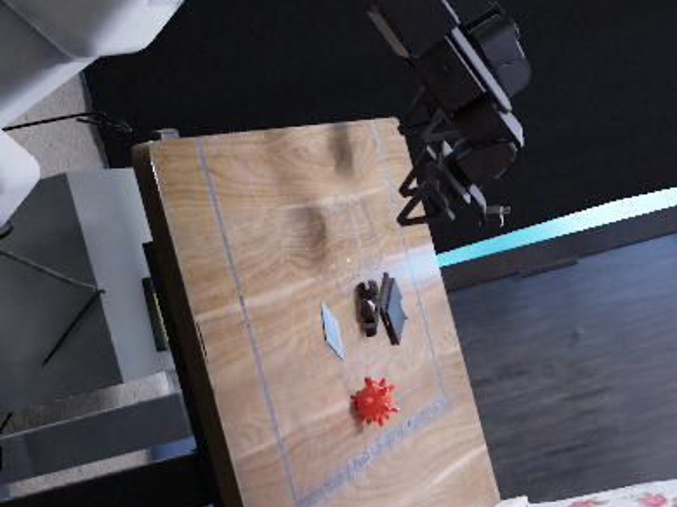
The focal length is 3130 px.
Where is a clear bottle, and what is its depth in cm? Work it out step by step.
Location: (351, 224)
Endpoints: (338, 196), (373, 284)
Span in pixels = √((373 - 338)² + (284 - 196)²) = 95 px
Physical span ≈ 14.4 cm
Depth = focal length · physical span / span in pixels = 3130 · 14.4 / 95 = 474.4 cm
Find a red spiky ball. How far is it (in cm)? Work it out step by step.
Location: (375, 403)
Endpoints: (369, 376), (379, 425)
Span in pixels = √((379 - 369)² + (425 - 376)²) = 50 px
Physical span ≈ 7.0 cm
Depth = focal length · physical span / span in pixels = 3130 · 7.0 / 50 = 438.2 cm
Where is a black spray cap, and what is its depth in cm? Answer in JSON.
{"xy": [367, 296], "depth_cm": 457.5}
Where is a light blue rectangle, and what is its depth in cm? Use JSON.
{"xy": [328, 325], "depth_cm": 437.2}
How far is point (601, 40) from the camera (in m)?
6.29
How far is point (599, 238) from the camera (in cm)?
634.9
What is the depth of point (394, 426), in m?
4.62
